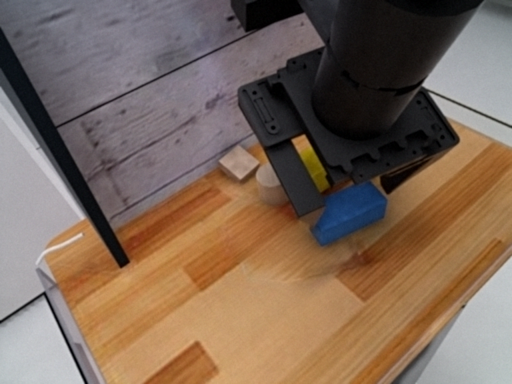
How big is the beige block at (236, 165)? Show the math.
Actual span: about 3.2 cm
Opposite edges: (227, 175), (249, 153)
Apparent span = sqrt((249 - 227)^2 + (175 - 153)^2) = 31 px
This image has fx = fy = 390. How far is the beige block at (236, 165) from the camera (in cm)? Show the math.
Depth = focal length * actual span / apparent span = 390 * 3.2 / 31 = 40.3 cm
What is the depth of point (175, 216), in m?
0.38
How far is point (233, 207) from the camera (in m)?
0.38
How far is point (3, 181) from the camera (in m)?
0.92
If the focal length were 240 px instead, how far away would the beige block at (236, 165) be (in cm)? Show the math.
Depth = focal length * actual span / apparent span = 240 * 3.2 / 31 = 24.8 cm
